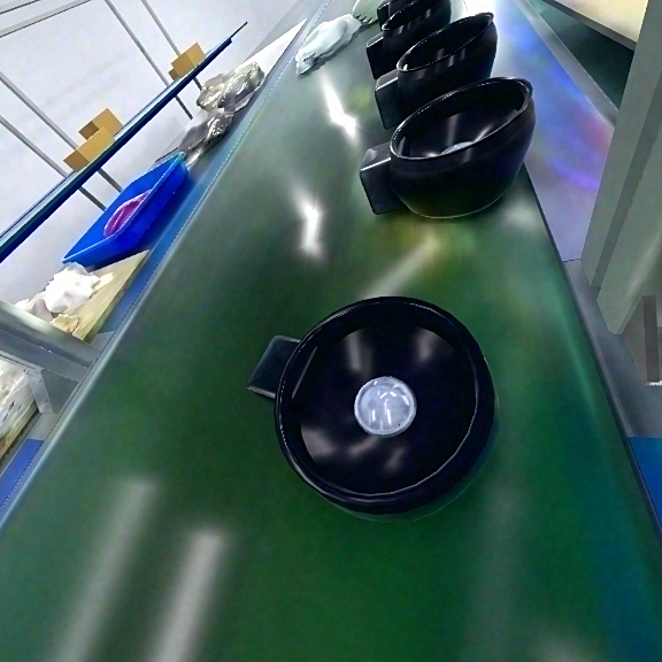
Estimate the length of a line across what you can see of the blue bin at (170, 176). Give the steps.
Physical size ≈ 27.8 cm
Edge pixels: (85, 266), (183, 157)
Size in pixels = √((183 - 85)² + (266 - 157)²) = 147 px
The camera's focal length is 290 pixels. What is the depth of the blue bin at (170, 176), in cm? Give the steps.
Depth = focal length · physical size / size in pixels = 290 · 27.8 / 147 = 54.8 cm
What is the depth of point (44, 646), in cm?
15.7
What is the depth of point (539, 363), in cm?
12.4
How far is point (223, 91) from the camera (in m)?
0.750
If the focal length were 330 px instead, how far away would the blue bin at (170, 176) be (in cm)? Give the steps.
Depth = focal length · physical size / size in pixels = 330 · 27.8 / 147 = 62.4 cm
